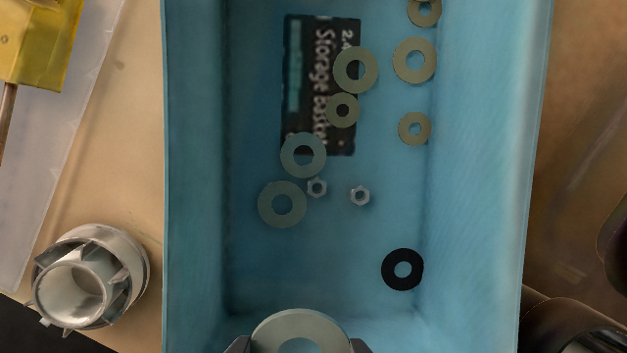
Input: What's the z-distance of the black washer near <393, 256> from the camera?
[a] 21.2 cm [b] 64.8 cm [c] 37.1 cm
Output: [a] 21.2 cm
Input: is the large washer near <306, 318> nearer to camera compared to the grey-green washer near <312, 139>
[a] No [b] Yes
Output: [b] Yes
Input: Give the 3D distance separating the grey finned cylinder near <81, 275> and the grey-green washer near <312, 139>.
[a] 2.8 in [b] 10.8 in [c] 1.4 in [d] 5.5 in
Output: [d] 5.5 in
